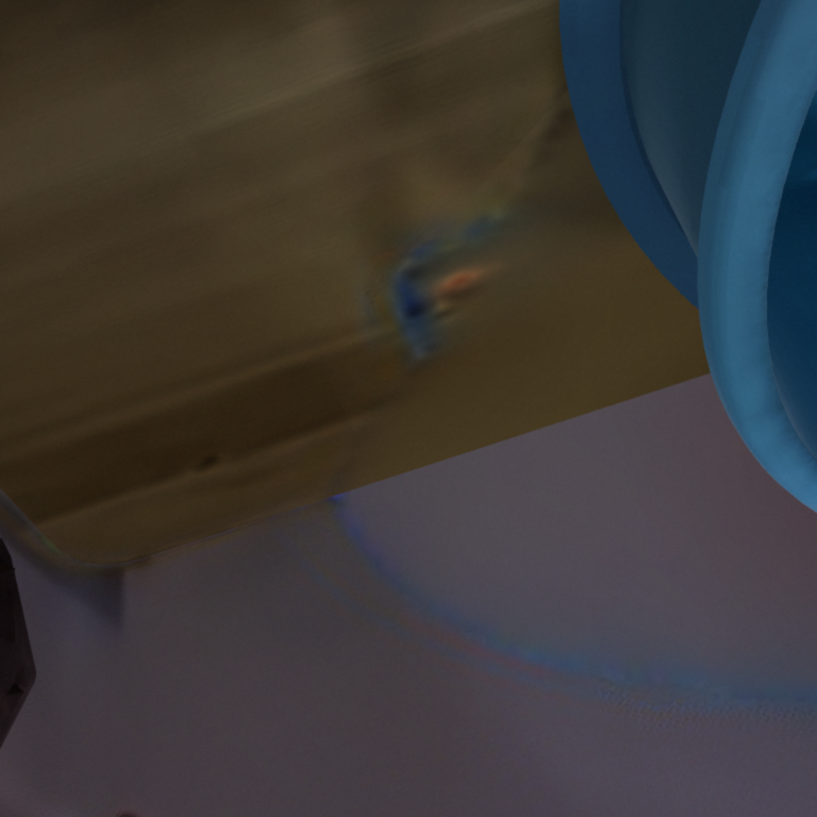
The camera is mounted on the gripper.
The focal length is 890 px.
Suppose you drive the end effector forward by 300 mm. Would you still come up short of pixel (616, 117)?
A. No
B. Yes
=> A
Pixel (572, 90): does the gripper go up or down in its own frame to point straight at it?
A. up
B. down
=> A
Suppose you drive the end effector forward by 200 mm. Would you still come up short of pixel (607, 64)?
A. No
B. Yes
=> A
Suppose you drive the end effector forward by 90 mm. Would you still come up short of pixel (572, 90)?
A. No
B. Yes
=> B
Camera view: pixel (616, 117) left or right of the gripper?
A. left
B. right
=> B
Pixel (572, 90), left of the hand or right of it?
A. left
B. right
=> B
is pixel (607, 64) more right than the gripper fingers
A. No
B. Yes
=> B
